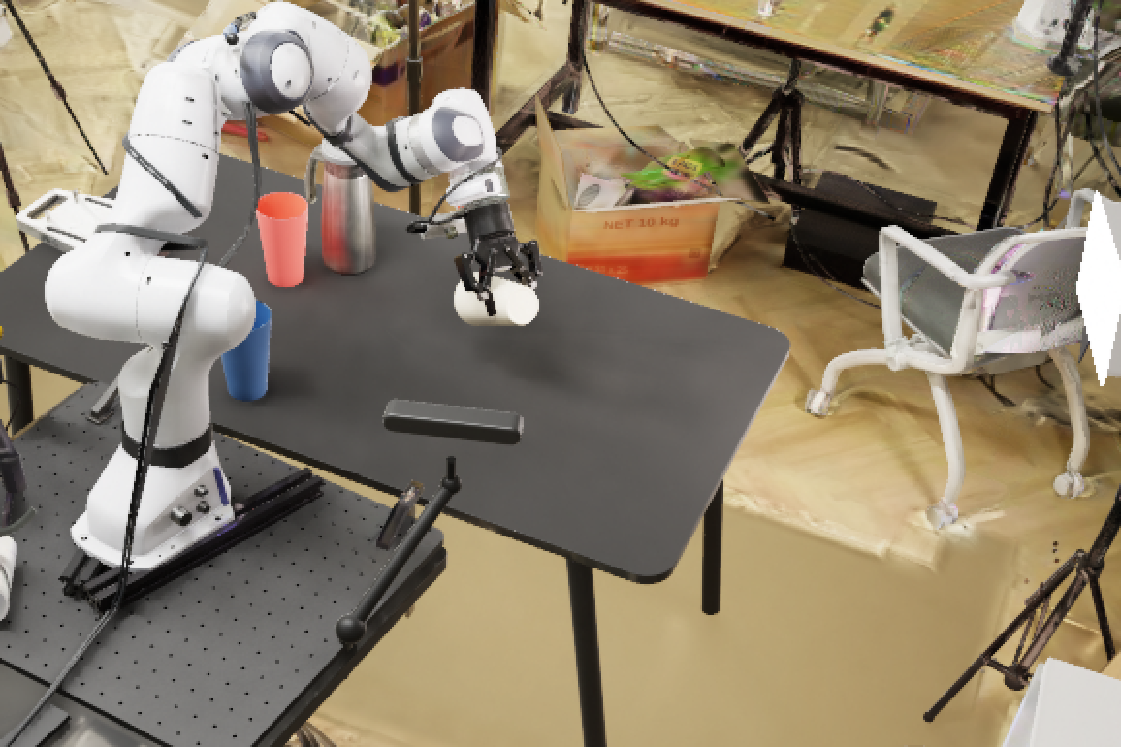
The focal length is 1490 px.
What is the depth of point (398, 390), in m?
2.433
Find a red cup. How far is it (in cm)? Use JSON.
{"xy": [274, 227], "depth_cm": 251.4}
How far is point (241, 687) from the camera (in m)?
1.891
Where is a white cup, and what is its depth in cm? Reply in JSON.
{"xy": [512, 305], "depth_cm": 232.6}
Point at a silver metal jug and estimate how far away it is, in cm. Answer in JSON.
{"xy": [353, 233], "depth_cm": 260.0}
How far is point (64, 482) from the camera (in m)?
2.137
